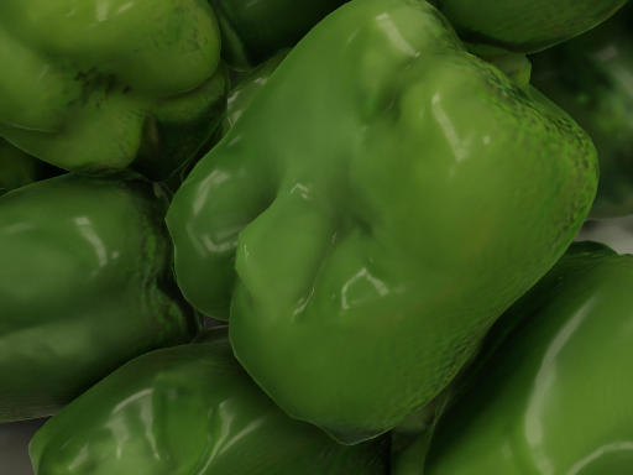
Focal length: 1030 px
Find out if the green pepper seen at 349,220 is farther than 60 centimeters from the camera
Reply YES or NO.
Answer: NO
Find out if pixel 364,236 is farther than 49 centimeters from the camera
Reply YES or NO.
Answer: NO
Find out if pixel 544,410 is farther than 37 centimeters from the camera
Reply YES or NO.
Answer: NO
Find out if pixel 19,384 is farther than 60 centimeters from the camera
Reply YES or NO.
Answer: NO
